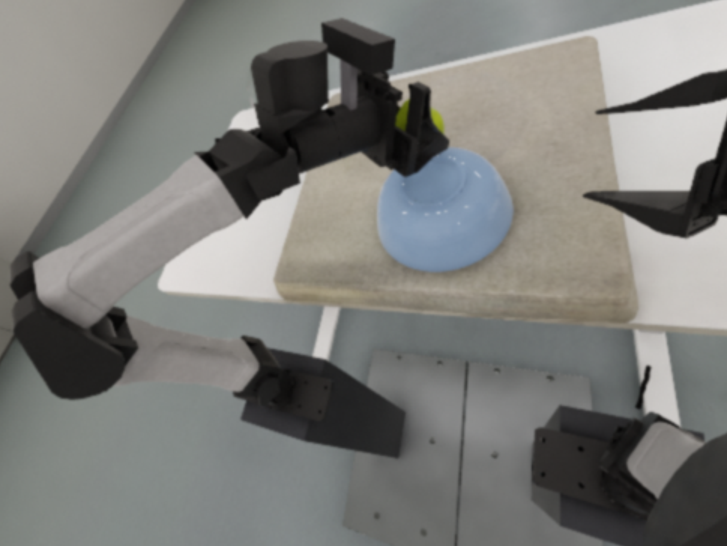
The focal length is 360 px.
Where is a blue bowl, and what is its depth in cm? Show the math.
Location: (464, 223)
Endpoints: (380, 239), (505, 186)
Apparent span = √((505 - 380)² + (239 - 186)²) = 136 px
True span ≈ 18.5 cm
Distance from the camera = focal length × true span / apparent span = 360 × 18.5 / 136 = 49.0 cm
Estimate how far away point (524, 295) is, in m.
0.461
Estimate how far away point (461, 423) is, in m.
1.110
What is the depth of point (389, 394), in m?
1.238
